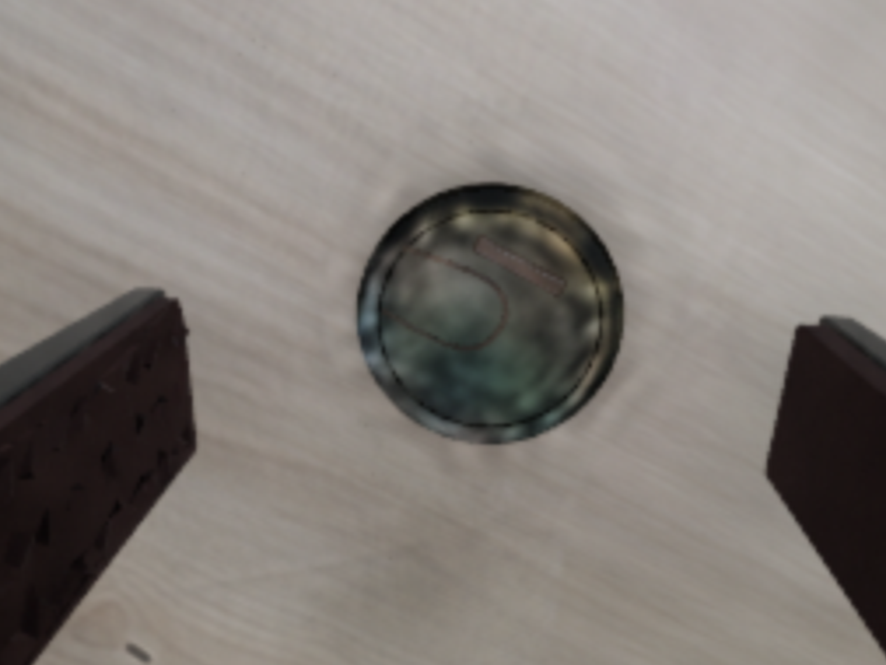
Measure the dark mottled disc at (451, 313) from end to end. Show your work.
Real size ≈ 4.8 cm
Endpoints: (357, 313), (622, 313)
Size in pixels = 622 − 357 = 265 px
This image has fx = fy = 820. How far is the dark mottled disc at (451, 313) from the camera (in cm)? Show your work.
Distance from the camera = focal length × real size / size in pixels = 820 × 4.8 / 265 = 14.9 cm
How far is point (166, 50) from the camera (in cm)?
13.3
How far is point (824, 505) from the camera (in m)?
0.083
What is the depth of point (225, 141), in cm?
13.9
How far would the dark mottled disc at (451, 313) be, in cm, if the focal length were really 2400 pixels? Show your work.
Distance from the camera = focal length × real size / size in pixels = 2400 × 4.8 / 265 = 43.5 cm
